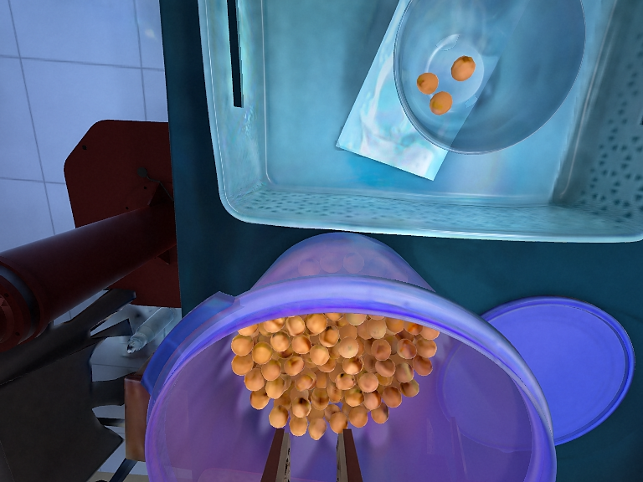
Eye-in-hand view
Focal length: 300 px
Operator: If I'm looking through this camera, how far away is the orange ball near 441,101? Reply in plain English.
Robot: 233 mm, roughly.
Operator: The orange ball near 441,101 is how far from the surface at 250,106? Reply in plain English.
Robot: 153 mm
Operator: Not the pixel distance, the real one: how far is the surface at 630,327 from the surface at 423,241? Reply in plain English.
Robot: They're about 245 mm apart.
